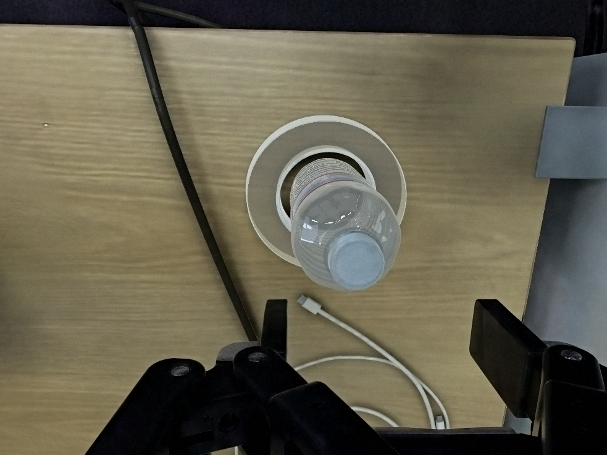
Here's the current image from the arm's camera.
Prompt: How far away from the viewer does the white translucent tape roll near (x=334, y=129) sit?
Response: Around 37.3 centimeters.

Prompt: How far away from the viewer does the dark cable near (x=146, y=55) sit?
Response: Around 36.2 centimeters.

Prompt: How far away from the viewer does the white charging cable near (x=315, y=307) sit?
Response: Around 43.5 centimeters.

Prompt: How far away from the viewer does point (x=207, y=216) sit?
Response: Around 41.6 centimeters.

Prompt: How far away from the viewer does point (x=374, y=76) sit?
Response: Around 39.2 centimeters.

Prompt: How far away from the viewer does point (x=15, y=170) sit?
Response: Around 40.1 centimeters.

